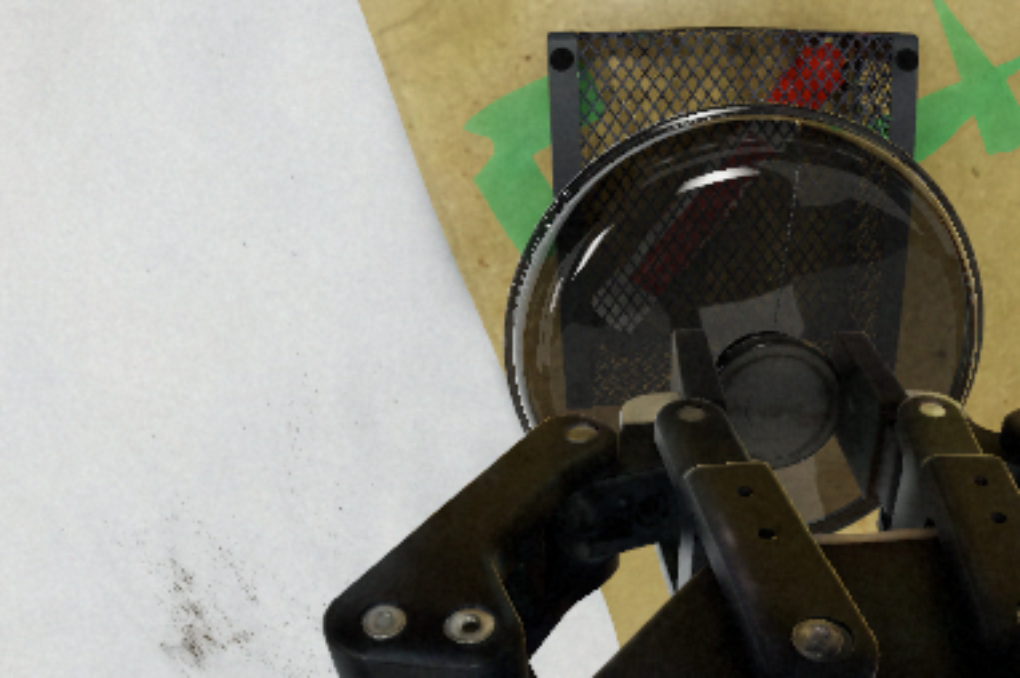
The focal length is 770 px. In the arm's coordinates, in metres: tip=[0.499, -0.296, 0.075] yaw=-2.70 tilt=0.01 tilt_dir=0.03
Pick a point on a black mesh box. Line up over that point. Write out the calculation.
Black mesh box: at (567, 81)
Where the gripper would land: (714, 242)
Gap right in the picture ≈ -0.047 m
Gap up in the picture ≈ 0.061 m
Picture right, in the arm's axes = (cos(yaw), sin(yaw)) = (cos(-2.70), sin(-2.70)) = (-0.904, -0.427)
Picture up, in the arm's axes = (-sin(yaw), cos(yaw)) = (0.427, -0.904)
Move = gap right · picture right + gap up · picture up = -0.047 · (-0.904, -0.427) + 0.061 · (0.427, -0.904) = (0.069, -0.035) m
Target = tip + move = (0.499, -0.296) + (0.069, -0.035) = (0.568, -0.331) m
Distance to move = √(0.069² + (-0.035)²) = 0.077 m
Lined up before the move (within 0.02 m)? 0.077 ≥ 0.02, so no
